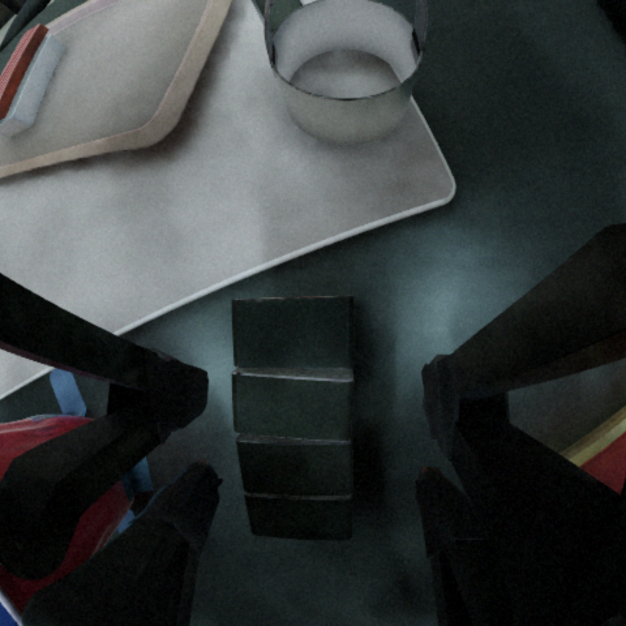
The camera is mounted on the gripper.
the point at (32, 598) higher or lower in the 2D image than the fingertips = lower
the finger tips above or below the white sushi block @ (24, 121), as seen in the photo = below
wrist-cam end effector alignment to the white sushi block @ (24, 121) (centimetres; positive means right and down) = [-19.6, -15.2]
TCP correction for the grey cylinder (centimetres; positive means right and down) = [+1.3, -15.7]
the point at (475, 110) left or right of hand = right
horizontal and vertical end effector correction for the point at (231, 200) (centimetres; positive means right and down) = [-3.6, -7.8]
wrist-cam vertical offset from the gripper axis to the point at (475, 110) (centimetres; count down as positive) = -12.2
